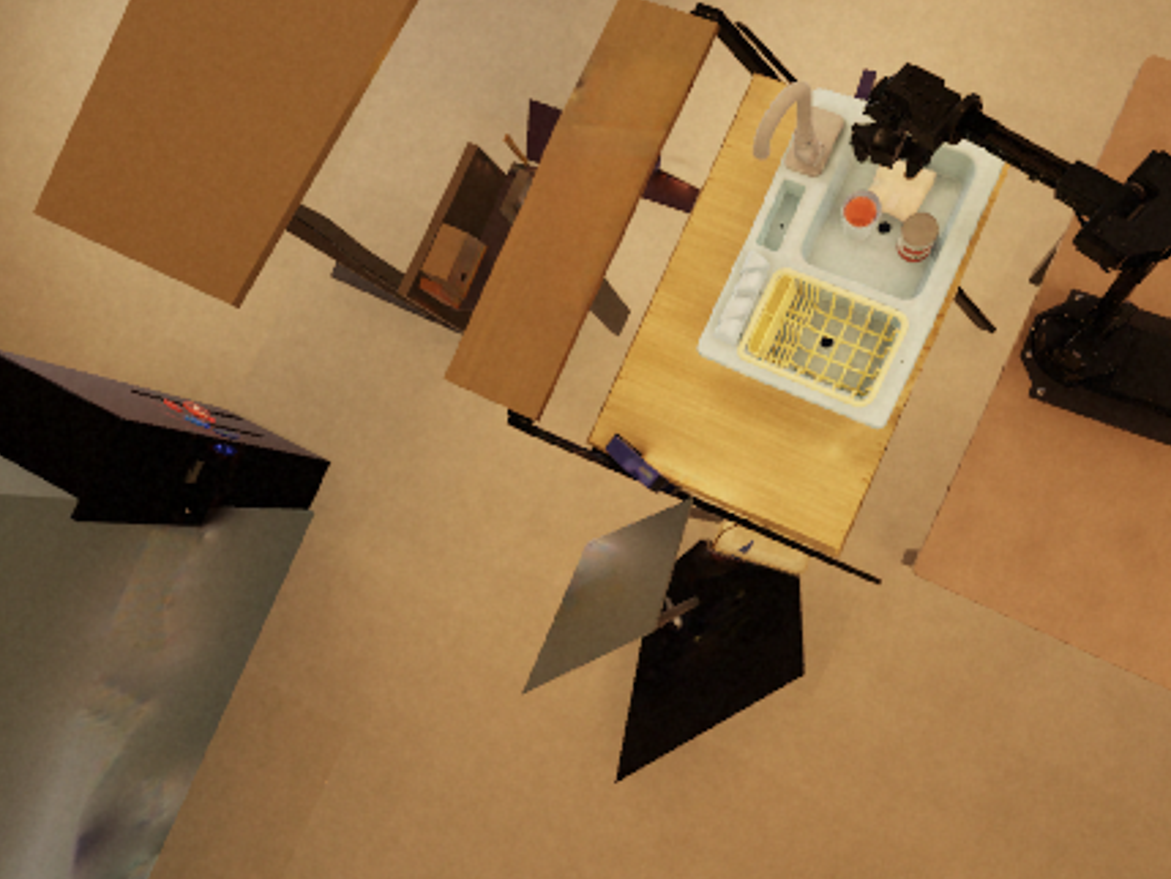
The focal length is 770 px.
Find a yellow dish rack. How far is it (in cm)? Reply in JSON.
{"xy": [776, 304], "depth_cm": 103.6}
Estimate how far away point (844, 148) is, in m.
1.014
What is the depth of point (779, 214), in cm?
106.1
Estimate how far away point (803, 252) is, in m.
1.037
